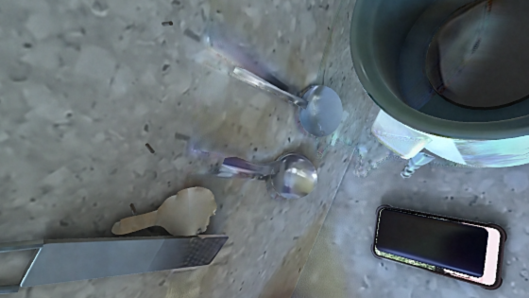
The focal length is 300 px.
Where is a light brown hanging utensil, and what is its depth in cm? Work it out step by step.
Location: (176, 209)
Endpoints: (122, 234), (216, 203)
Apparent span = √((216 − 122)² + (234 − 203)²) = 99 px
True span ≈ 8.5 cm
Distance = focal length × true span ÷ apparent span = 300 × 8.5 ÷ 99 = 25.8 cm
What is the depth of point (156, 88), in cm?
23.5
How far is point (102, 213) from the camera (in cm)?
23.8
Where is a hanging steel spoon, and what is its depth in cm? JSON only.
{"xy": [286, 173], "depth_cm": 40.0}
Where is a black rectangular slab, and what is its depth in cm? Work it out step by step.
Location: (422, 241)
Endpoints: (427, 264), (436, 218)
Apparent span = √((436 − 427)² + (264 − 218)²) = 47 px
True span ≈ 6.5 cm
Distance = focal length × true span ÷ apparent span = 300 × 6.5 ÷ 47 = 41.5 cm
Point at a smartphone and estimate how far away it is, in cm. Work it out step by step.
Location: (497, 233)
Endpoints: (434, 273), (444, 215)
Apparent span = √((444 − 434)² + (273 − 215)²) = 59 px
True span ≈ 8.1 cm
Distance = focal length × true span ÷ apparent span = 300 × 8.1 ÷ 59 = 41.2 cm
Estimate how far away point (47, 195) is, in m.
0.206
